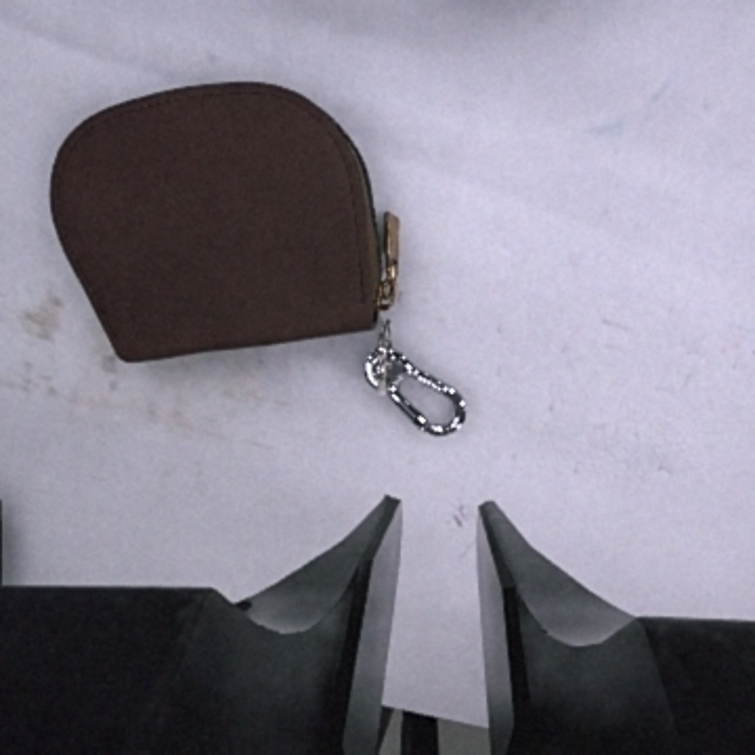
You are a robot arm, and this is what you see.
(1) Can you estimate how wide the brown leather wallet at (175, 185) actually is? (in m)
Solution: 0.110 m.
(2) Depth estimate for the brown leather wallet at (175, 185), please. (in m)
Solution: 0.168 m.
